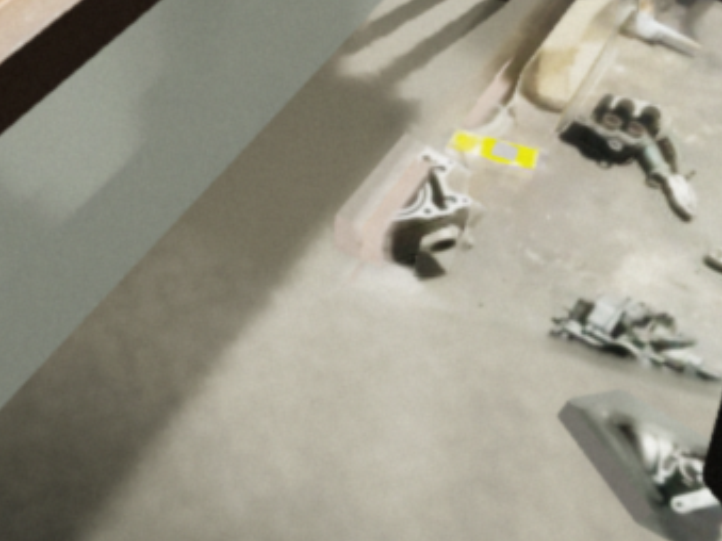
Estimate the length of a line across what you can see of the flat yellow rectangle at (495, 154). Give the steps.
Real span ≈ 12.6 cm
Opposite edges: (449, 142), (536, 165)
Apparent span = sqrt((536 - 449)^2 + (165 - 142)^2) = 90 px
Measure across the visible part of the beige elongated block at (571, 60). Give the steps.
Real span ≈ 8.5 cm
Opposite edges: (543, 43), (589, 72)
Apparent span = sqrt((589 - 543)^2 + (72 - 43)^2) = 54 px
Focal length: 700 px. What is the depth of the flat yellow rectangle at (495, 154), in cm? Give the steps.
Distance from the camera = focal length * real span / apparent span = 700 * 12.6 / 90 = 98.0 cm
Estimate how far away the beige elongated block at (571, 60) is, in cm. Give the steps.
Distance from the camera = focal length * real span / apparent span = 700 * 8.5 / 54 = 110.2 cm
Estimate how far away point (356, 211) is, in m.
0.898
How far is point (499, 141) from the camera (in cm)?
102.7
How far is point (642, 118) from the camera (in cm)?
101.9
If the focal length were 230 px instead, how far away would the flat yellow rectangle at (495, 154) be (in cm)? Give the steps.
Distance from the camera = focal length * real span / apparent span = 230 * 12.6 / 90 = 32.2 cm
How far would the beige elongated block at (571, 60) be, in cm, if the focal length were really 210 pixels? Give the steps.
Distance from the camera = focal length * real span / apparent span = 210 * 8.5 / 54 = 33.1 cm
